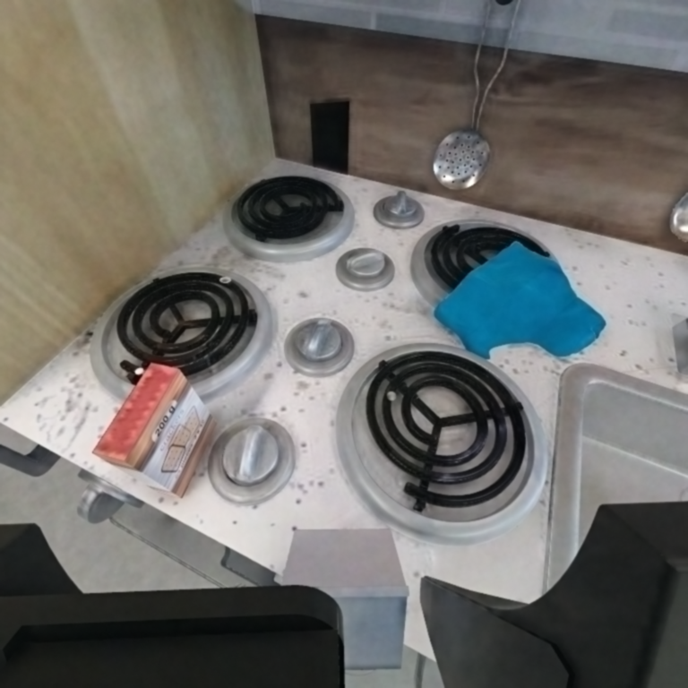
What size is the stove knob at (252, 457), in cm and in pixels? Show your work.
True size ≈ 3.4 cm
Edge pixels: (232, 437), (270, 475)
Apparent size = √((270 − 232)² + (475 − 437)²) = 54 px
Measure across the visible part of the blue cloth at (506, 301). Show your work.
True size ≈ 9.4 cm
Edge pixels: (475, 268), (560, 356)
Apparent size = √((560 − 475)² + (356 − 268)²) = 122 px
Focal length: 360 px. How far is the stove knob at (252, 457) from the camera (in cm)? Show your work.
Distance = focal length × true size / apparent size = 360 × 3.4 / 54 = 22.7 cm
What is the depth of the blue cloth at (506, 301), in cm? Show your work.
Distance = focal length × true size / apparent size = 360 × 9.4 / 122 = 27.7 cm
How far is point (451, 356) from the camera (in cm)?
25.1
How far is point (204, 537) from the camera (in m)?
0.315
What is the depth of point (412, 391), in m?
0.234
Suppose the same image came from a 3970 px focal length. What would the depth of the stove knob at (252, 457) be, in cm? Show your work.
Distance = focal length × true size / apparent size = 3970 × 3.4 / 54 = 250.0 cm
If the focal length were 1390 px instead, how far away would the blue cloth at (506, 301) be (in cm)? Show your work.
Distance = focal length × true size / apparent size = 1390 × 9.4 / 122 = 107.1 cm
